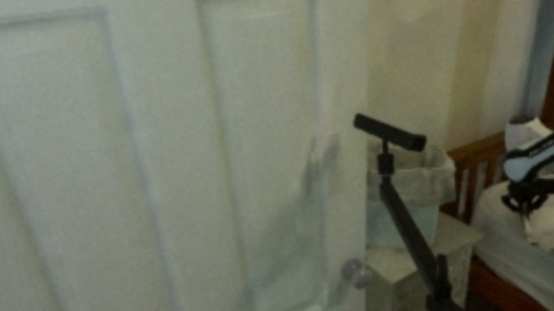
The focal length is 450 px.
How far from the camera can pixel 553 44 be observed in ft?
5.97

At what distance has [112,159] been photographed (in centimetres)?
76.0

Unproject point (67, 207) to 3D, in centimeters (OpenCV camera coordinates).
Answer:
(-35.4, 8.9, 75.6)

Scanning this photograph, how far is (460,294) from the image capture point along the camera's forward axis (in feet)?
5.05

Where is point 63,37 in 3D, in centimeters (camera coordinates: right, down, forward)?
(-31.5, -17.3, 67.0)

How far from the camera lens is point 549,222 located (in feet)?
4.51

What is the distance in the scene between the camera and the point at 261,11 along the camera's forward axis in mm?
781

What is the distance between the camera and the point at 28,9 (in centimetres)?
63.5

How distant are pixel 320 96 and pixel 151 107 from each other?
33.0 cm

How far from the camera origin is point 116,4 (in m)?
0.68

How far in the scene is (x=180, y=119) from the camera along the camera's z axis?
78.4 centimetres

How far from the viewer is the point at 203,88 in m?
0.78

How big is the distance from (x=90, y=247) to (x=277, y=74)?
0.46 meters

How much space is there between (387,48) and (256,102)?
69.7 cm

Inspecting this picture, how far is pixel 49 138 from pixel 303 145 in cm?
46.1

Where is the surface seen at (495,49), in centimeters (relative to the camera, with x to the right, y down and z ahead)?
(80.4, -38.5, 164.4)
